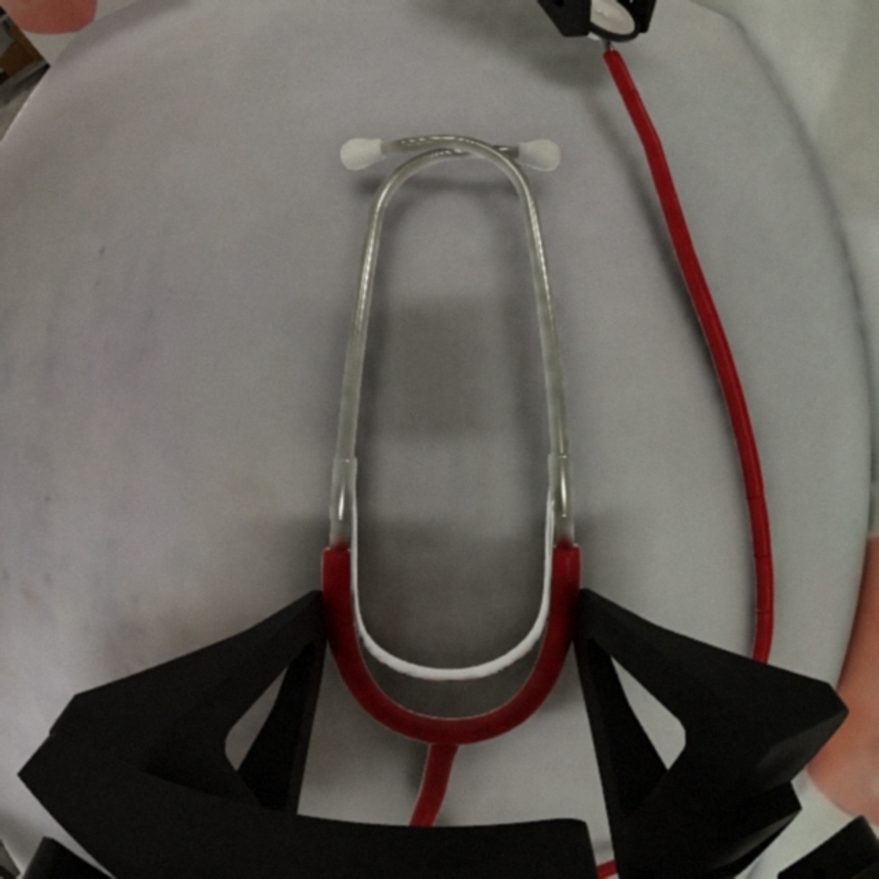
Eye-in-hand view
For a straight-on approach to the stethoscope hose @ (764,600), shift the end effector 13 cm to the right and 2 cm down.
